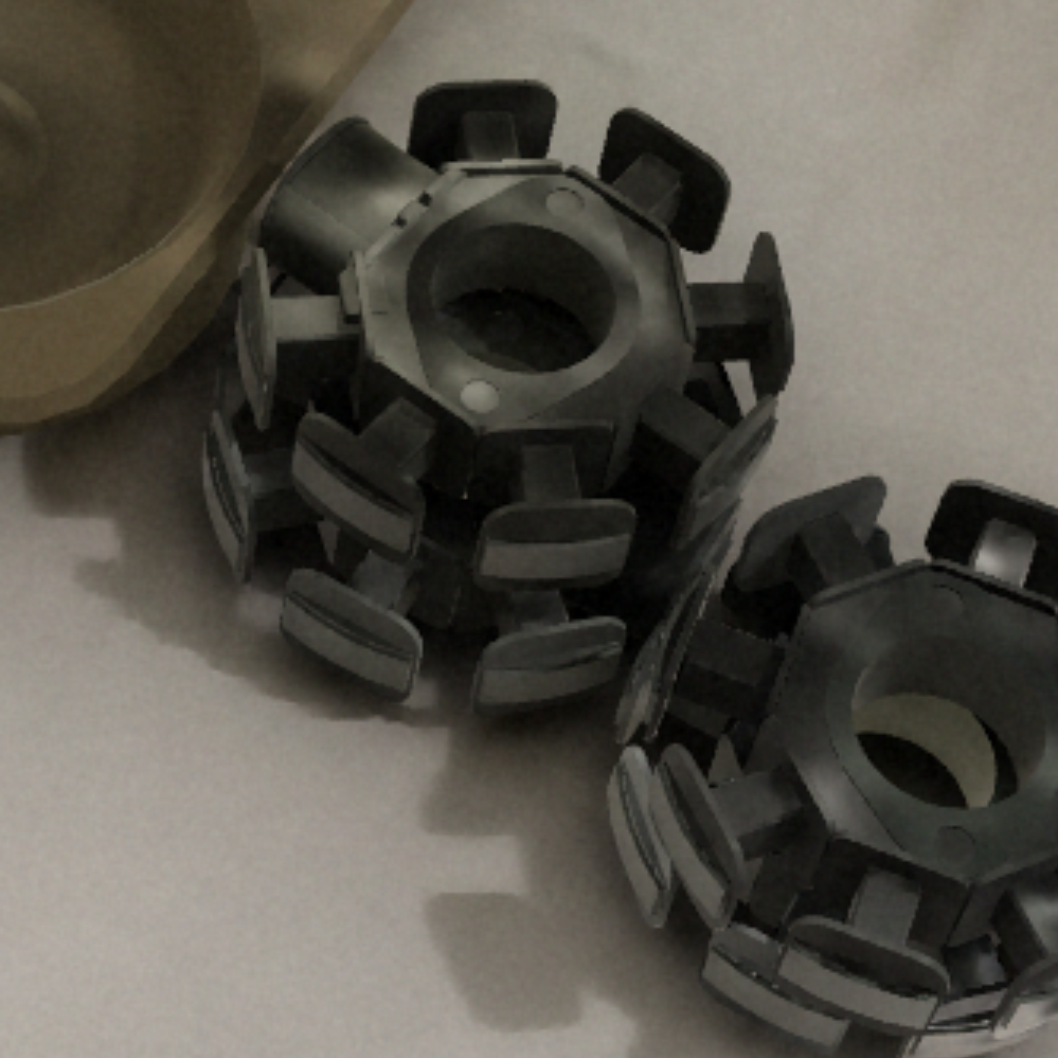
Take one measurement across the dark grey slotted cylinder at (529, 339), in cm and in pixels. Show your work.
Actual span ~ 9.0 cm
Edge pixels: (251, 259), (774, 411)
Span in the image = sqrt((774 - 251)**2 + (411 - 259)**2) = 545 px
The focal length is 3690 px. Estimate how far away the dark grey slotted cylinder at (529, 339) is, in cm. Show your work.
Depth = focal length * actual span / span in the image = 3690 * 9.0 / 545 = 60.9 cm
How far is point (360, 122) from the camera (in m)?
0.591
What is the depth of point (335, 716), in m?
0.578
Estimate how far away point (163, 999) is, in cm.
54.6
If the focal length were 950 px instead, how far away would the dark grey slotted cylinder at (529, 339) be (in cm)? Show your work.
Depth = focal length * actual span / span in the image = 950 * 9.0 / 545 = 15.7 cm
